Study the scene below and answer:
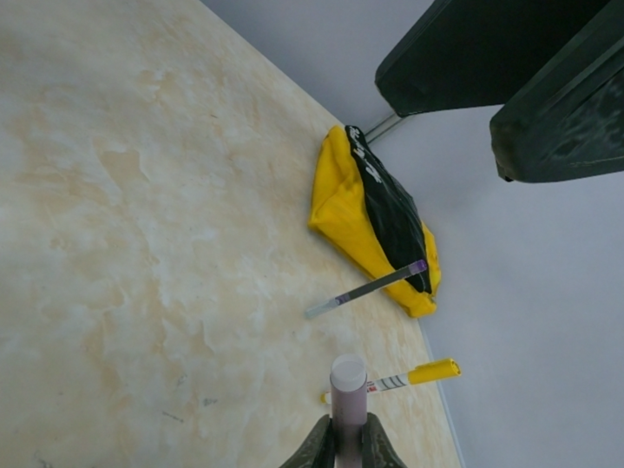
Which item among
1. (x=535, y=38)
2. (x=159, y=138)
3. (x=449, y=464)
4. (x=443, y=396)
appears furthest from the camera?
(x=443, y=396)

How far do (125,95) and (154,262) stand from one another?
157mm

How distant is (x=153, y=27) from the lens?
1.186 feet

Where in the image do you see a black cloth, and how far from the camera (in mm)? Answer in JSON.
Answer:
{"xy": [403, 222], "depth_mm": 462}

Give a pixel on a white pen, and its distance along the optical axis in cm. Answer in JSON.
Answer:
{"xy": [384, 383], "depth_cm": 24.5}

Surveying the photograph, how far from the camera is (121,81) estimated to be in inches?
11.81

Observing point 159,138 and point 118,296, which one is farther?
point 159,138

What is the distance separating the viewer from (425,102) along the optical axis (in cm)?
7.9

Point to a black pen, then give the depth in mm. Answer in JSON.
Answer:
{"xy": [360, 293], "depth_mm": 287}

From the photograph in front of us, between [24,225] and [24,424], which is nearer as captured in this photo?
[24,424]

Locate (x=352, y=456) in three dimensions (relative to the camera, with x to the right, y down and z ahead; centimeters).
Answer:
(1.6, 8.0, 10.4)

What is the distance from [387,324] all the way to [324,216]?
19.5 cm

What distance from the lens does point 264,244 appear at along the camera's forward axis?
33.2 centimetres

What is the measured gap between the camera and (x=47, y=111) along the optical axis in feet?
0.80

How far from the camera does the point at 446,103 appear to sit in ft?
0.26

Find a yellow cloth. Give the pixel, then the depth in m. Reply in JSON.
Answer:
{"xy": [332, 194], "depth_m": 0.402}

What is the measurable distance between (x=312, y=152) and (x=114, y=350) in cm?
38.1

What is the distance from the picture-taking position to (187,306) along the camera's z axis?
246 mm

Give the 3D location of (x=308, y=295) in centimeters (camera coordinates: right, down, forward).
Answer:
(0.1, 7.1, 34.4)

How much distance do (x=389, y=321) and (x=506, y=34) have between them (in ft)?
1.39

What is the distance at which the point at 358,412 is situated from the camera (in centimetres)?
9.4
